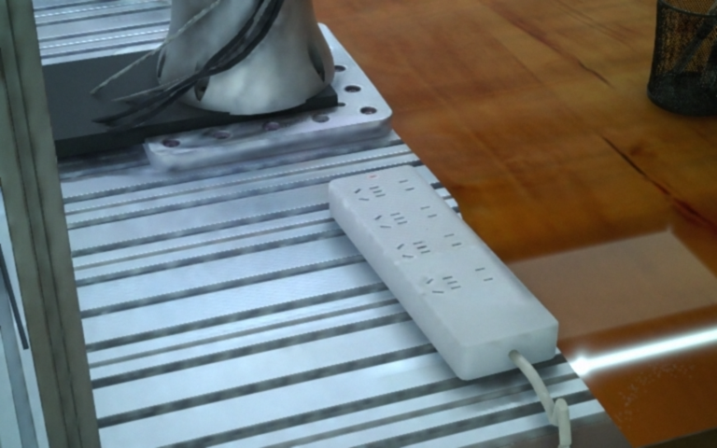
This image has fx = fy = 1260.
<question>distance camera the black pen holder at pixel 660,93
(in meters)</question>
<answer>1.164 m</answer>
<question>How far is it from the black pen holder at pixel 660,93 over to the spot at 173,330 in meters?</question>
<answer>0.526 m</answer>
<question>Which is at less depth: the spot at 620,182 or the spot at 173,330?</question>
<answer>The spot at 173,330</answer>
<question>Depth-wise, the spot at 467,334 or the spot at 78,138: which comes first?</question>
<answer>The spot at 467,334</answer>
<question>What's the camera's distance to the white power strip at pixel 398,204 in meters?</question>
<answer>0.977 m</answer>
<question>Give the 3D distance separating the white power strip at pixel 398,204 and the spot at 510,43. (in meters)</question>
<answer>0.374 m</answer>
